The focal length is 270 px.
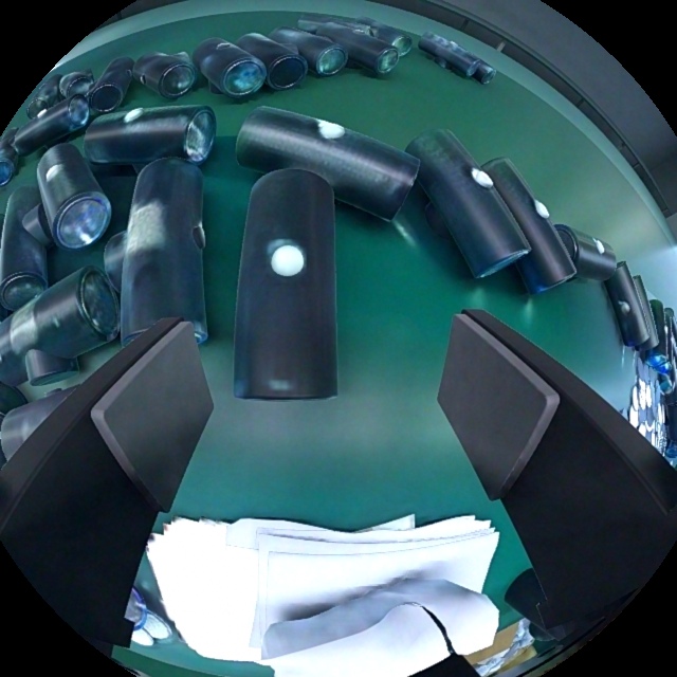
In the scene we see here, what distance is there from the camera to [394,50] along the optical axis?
18.7 centimetres

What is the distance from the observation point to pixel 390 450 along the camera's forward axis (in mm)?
154

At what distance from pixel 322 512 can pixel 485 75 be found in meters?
0.665

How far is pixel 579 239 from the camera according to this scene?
0.158 m

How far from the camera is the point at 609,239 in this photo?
0.283 metres

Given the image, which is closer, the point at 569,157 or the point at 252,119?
the point at 252,119

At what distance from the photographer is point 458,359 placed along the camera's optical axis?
0.199 feet

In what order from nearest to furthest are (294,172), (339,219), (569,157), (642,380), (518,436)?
1. (518,436)
2. (294,172)
3. (339,219)
4. (642,380)
5. (569,157)

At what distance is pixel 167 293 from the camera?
10.4cm

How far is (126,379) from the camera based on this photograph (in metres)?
0.035

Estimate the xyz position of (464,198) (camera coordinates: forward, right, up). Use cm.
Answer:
(14.5, 8.1, 9.0)

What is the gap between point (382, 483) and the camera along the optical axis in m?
0.149

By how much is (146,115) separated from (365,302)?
20.8 centimetres

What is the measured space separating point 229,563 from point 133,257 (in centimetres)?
18.0

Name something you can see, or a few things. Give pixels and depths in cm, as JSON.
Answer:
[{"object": "dark cylinder", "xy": [292, 270], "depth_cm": 10.3}]

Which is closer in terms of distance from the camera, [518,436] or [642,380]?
[518,436]

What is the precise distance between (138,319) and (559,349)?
1.032 feet

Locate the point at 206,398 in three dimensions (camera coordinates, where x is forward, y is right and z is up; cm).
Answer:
(6.6, -3.5, -1.6)
